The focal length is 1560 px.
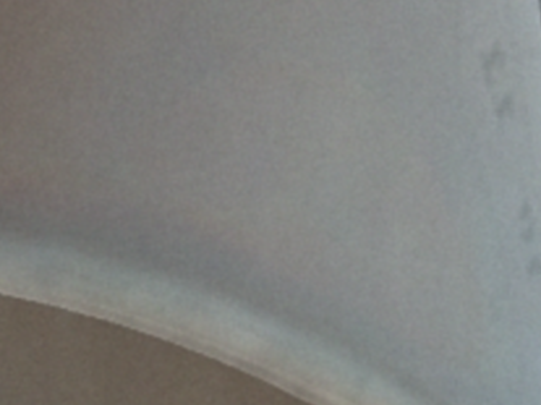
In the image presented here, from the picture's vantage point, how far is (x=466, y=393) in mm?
76

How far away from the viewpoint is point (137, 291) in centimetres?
6.8

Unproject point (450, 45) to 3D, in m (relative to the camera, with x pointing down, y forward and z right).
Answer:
(-0.010, 0.104, 0.012)

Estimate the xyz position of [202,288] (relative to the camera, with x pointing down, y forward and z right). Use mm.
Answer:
(4, 69, -3)

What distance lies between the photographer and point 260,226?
0.076m

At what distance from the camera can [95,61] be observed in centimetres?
8.2

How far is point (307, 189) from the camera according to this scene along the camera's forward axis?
3.16 inches

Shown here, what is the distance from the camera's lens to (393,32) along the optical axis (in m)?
0.098

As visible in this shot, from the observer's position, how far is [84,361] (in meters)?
0.163

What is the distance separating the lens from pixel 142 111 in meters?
0.080

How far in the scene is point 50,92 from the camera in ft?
0.260

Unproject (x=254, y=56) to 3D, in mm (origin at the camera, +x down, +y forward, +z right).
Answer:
(-8, 87, -1)
